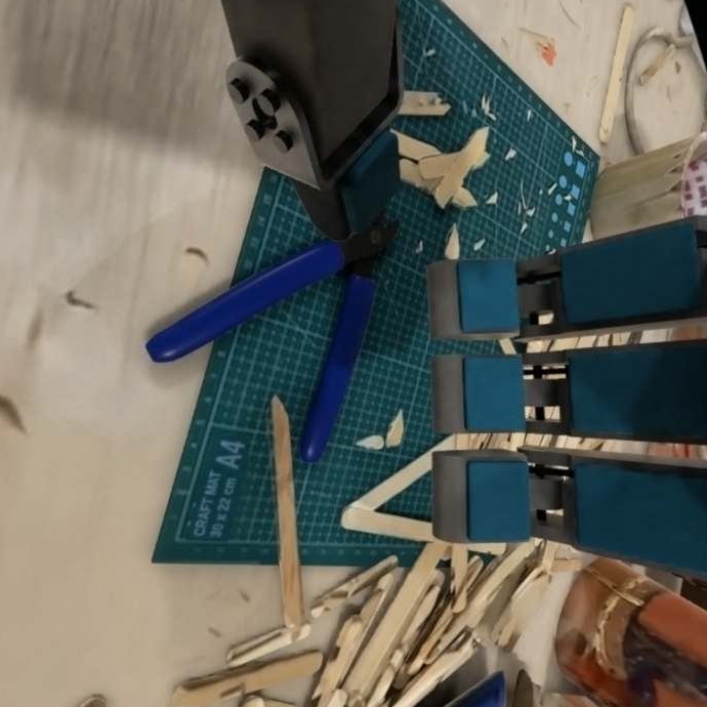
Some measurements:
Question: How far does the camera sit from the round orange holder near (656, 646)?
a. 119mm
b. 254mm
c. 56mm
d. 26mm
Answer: b

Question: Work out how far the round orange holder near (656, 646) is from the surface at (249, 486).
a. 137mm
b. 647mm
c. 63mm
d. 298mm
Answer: d

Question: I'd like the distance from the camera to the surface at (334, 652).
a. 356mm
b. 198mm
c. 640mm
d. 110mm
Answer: b

